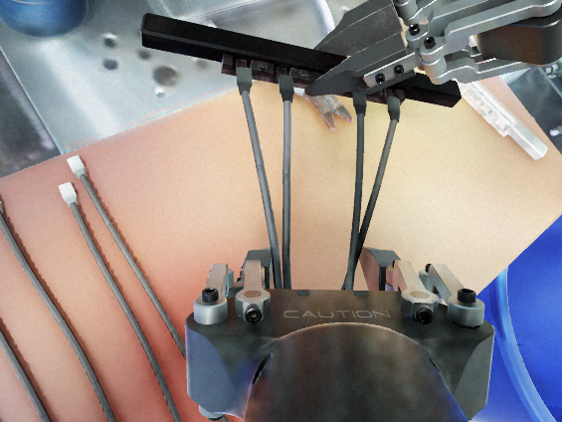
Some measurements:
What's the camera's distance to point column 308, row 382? approximately 2.8 inches
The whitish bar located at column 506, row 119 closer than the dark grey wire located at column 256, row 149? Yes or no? no
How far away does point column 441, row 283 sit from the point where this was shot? approximately 5.2 inches
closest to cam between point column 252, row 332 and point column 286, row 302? point column 252, row 332
